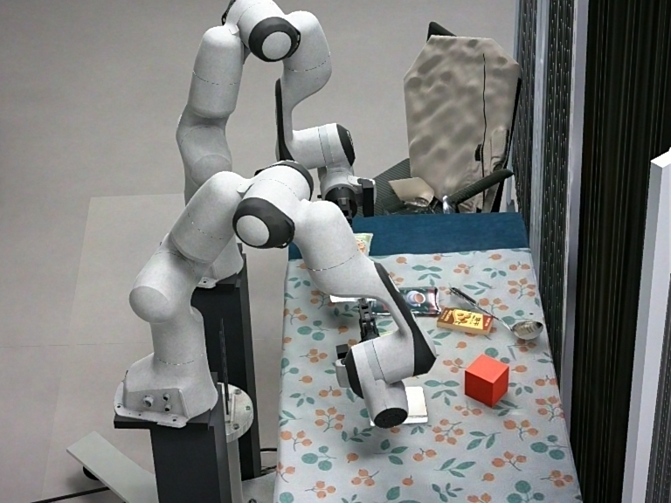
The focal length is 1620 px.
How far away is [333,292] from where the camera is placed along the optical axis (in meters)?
3.122

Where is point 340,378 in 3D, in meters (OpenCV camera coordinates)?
(0.010, 0.264, 3.359)

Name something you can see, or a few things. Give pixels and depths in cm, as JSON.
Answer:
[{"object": "beige chair cover", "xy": [459, 134], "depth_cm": 448.0}, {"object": "silver ladle", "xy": [524, 330], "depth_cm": 362.5}, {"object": "orange red cube", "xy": [484, 389], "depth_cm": 346.9}]

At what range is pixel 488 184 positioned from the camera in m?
4.339

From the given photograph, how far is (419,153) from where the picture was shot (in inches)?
183.70

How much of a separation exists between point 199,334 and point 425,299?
0.644 m

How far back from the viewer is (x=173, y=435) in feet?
11.433

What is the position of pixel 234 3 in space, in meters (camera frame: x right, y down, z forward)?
(-0.225, -0.553, 3.612)

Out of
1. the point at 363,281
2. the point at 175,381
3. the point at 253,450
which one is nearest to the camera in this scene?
the point at 363,281

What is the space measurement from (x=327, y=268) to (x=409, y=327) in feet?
0.728

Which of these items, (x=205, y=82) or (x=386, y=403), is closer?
(x=386, y=403)

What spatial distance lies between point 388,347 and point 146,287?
1.624ft

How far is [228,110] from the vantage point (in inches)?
143.10

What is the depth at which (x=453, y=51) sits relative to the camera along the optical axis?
4424mm

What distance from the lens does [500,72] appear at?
4.282 m

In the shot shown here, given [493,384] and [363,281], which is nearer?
[363,281]

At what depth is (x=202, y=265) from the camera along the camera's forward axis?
3299 mm

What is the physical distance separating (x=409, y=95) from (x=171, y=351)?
154.1cm
